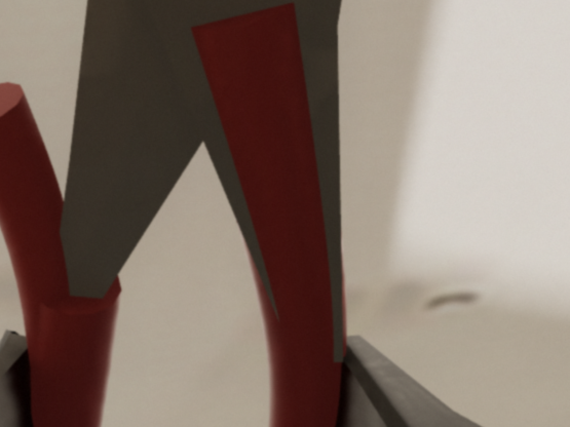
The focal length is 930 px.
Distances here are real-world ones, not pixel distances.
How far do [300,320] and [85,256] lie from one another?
0.100 ft

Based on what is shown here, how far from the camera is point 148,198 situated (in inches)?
4.59

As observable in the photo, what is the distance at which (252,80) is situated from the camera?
103mm

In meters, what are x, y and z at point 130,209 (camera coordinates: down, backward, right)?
(0.000, -0.117, -0.020)

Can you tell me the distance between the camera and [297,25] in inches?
4.02

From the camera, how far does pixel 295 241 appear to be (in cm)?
11.8

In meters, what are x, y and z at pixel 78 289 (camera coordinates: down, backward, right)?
(0.010, -0.125, -0.028)

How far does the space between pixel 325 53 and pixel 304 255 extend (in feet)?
0.090

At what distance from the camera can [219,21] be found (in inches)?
3.96

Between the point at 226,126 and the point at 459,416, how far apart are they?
0.043 meters

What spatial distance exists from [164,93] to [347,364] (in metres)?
0.048

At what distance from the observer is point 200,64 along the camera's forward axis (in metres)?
0.104

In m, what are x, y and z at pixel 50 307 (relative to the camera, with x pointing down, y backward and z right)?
(0.013, -0.122, -0.032)

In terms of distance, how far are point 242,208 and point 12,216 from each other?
2.9 centimetres

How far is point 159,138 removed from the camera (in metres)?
0.112

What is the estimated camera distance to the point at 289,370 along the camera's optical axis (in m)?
0.133

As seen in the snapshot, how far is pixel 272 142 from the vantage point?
10.8 cm
